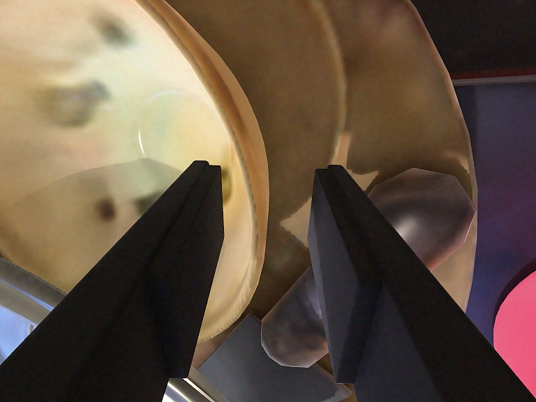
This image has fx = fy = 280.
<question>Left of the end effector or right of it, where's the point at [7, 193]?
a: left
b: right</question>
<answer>a</answer>
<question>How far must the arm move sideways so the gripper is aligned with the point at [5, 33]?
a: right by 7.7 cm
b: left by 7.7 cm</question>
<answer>b</answer>
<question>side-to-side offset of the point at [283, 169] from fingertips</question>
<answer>Right by 0.6 cm</answer>
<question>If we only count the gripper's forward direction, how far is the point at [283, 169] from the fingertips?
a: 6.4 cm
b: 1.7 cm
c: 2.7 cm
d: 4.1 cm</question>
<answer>d</answer>
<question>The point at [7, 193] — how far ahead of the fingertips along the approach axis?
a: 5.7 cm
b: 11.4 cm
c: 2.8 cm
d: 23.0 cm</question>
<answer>c</answer>
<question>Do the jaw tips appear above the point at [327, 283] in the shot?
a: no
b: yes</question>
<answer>b</answer>
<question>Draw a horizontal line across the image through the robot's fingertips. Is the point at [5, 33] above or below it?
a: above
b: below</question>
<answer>a</answer>
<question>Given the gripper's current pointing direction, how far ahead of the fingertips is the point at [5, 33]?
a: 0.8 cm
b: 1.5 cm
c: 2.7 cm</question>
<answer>c</answer>
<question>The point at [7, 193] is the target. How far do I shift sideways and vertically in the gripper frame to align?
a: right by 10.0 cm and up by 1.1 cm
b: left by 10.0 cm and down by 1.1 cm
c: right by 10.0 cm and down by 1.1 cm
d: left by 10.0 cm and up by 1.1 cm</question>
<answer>b</answer>
